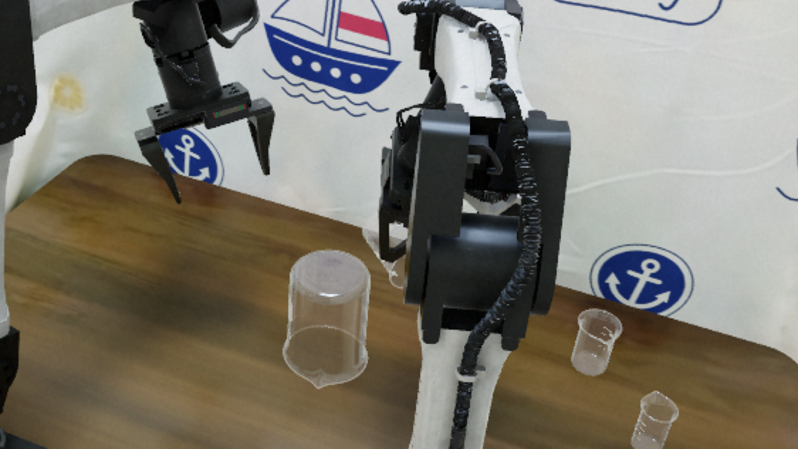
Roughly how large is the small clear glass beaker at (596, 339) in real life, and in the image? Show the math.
Real span ≈ 7.6 cm
Endpoints: (589, 374), (602, 310)
Span in the image = √((602 − 589)² + (374 − 310)²) = 65 px
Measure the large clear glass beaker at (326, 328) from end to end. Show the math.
Real span ≈ 15.1 cm
Endpoints: (324, 386), (329, 250)
Span in the image = √((329 − 324)² + (386 − 250)²) = 136 px
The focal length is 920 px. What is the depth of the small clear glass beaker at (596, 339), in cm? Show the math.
Depth = focal length × real span / span in the image = 920 × 7.6 / 65 = 107.6 cm
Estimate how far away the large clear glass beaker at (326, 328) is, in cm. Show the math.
Depth = focal length × real span / span in the image = 920 × 15.1 / 136 = 102.1 cm
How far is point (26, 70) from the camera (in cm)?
72.4
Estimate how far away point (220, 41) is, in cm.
94.6
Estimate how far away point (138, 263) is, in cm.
117.5
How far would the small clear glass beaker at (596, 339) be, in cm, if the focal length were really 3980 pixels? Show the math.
Depth = focal length × real span / span in the image = 3980 × 7.6 / 65 = 465.4 cm
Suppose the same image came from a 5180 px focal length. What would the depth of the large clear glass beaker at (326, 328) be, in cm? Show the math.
Depth = focal length × real span / span in the image = 5180 × 15.1 / 136 = 575.1 cm
